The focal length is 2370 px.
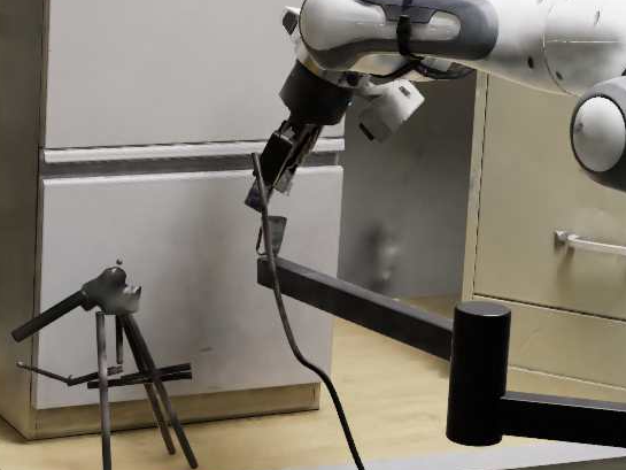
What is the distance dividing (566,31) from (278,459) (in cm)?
74.5

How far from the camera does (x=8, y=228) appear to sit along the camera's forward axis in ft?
9.14

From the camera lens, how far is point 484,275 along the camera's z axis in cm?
301.3

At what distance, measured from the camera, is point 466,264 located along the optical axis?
3022mm

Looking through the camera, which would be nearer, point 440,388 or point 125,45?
point 125,45

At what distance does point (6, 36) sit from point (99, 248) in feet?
0.89

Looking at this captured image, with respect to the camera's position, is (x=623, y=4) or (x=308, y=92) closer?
(x=623, y=4)

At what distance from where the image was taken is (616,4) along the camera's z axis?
2201 mm

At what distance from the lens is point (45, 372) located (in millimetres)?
2622

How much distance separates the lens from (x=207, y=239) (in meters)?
2.78

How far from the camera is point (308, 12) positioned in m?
2.41

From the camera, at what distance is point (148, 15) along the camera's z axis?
2.68m

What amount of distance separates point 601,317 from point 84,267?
2.186 ft

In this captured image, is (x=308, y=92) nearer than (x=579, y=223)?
Yes

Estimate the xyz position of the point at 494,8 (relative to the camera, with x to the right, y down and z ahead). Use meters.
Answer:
(0.175, -0.218, 2.278)

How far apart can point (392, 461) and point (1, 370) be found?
1.571ft

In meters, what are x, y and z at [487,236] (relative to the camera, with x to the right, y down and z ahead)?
(0.221, 0.001, 3.001)

